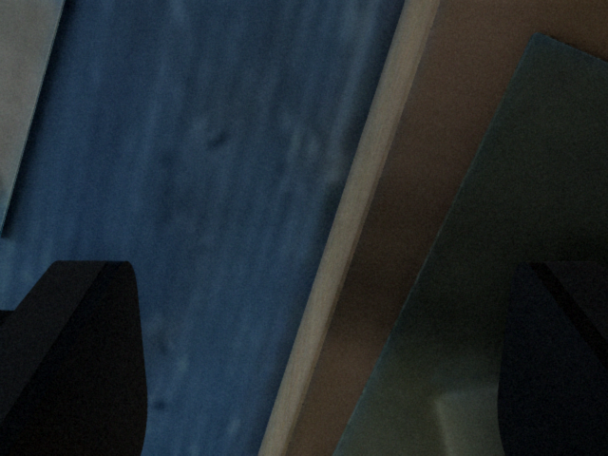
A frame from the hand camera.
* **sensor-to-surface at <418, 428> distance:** 11 cm
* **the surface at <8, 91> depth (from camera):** 11 cm
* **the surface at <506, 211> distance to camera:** 9 cm
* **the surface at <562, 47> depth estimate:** 9 cm
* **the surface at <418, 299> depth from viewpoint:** 10 cm
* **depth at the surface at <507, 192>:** 9 cm
